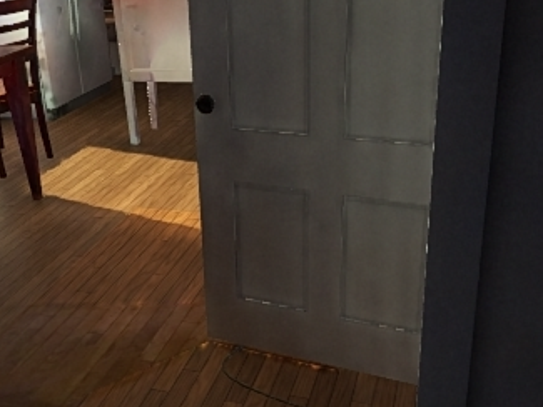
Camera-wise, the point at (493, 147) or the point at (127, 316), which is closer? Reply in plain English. The point at (493, 147) sits closer.
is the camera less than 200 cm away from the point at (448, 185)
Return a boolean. True
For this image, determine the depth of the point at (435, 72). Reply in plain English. The depth is 177 cm.
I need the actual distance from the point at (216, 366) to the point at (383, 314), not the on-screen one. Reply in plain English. 54 cm or so.
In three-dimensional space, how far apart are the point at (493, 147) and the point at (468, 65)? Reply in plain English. 15 cm or so.
